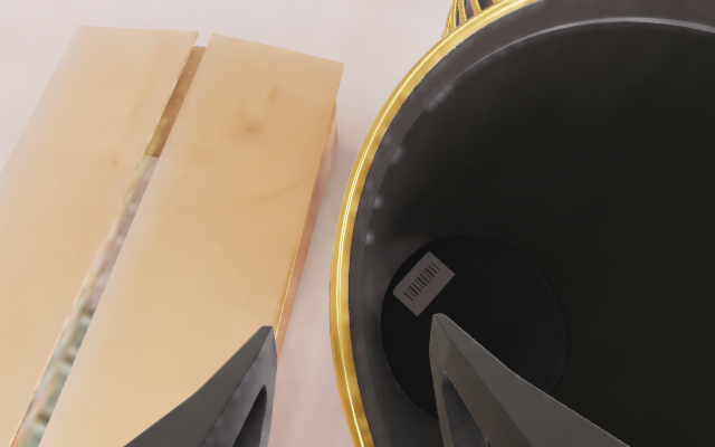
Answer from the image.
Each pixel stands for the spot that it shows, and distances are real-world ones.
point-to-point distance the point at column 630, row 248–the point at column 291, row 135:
35 centimetres
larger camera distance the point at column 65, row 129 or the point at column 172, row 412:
the point at column 65, row 129
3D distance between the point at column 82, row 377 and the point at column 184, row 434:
40 centimetres
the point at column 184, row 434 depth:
6 centimetres
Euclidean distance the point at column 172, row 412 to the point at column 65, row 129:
53 centimetres
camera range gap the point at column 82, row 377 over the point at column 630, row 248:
8 centimetres
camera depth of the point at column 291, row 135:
46 centimetres
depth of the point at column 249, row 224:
43 centimetres
